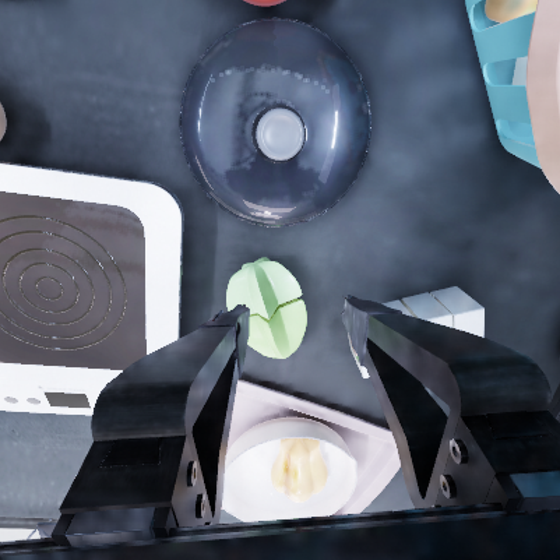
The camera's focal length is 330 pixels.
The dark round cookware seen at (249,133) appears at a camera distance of 0.190 metres.
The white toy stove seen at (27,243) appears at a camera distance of 0.188 metres.
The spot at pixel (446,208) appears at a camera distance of 0.232 metres.
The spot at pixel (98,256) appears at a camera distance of 0.194 metres.
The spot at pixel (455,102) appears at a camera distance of 0.204 metres.
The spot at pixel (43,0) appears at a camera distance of 0.171 metres.
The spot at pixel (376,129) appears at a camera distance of 0.208 metres.
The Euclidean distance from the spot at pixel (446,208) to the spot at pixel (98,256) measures 0.228 metres.
